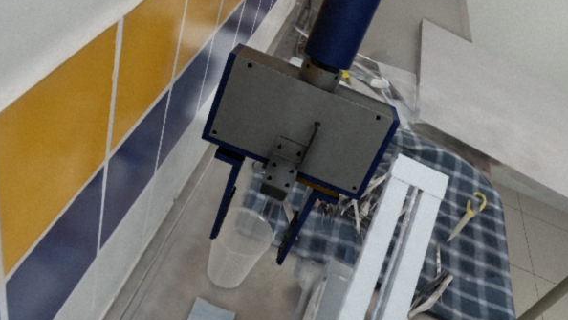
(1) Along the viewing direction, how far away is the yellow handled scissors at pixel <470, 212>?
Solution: 884 mm
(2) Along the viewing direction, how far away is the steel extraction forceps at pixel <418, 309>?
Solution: 688 mm
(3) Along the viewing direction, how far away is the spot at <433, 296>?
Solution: 712 mm
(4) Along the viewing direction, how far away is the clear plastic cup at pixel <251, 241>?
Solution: 630 mm
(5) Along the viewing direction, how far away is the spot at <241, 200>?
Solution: 741 mm
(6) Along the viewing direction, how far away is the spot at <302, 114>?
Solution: 433 mm
